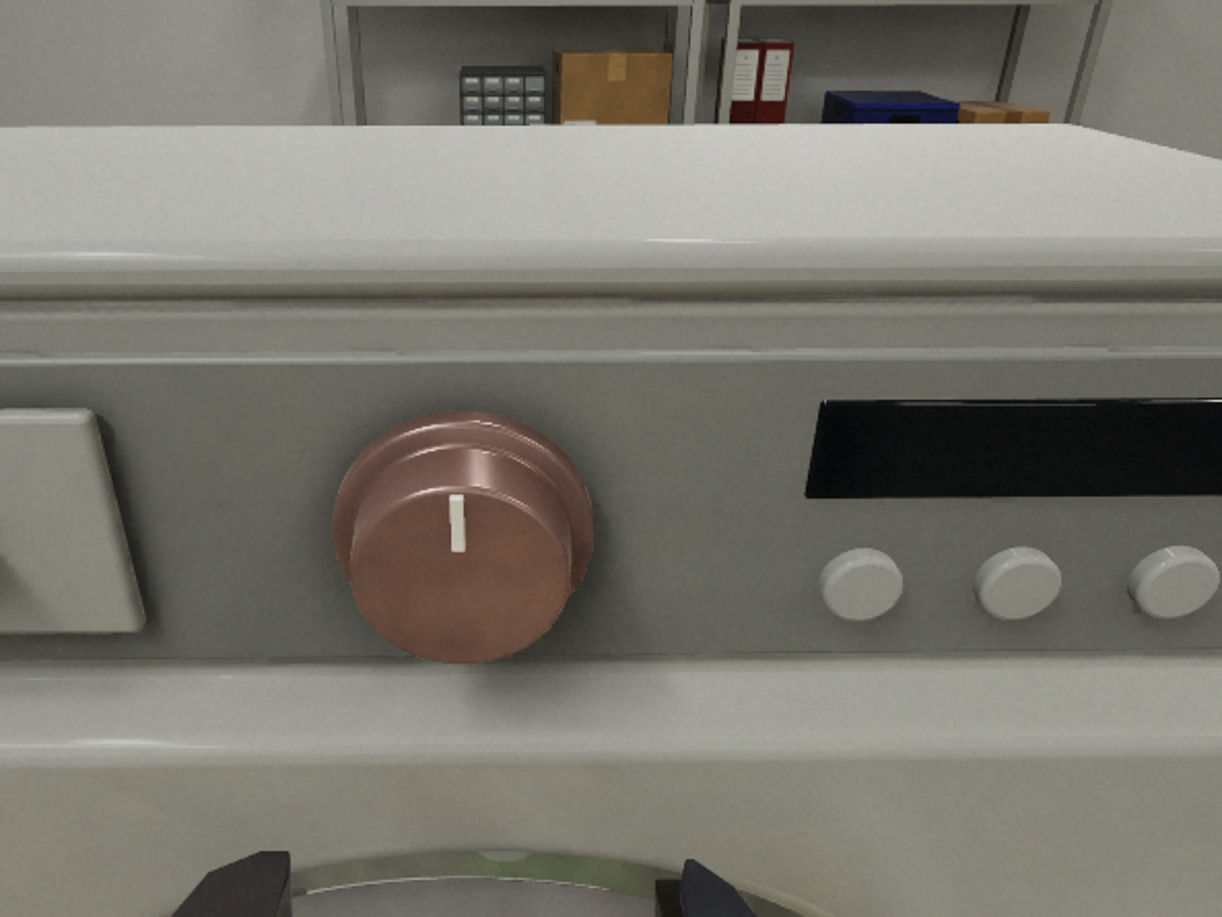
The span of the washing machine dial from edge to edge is 4.9 cm.
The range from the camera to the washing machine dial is 14.0 cm.
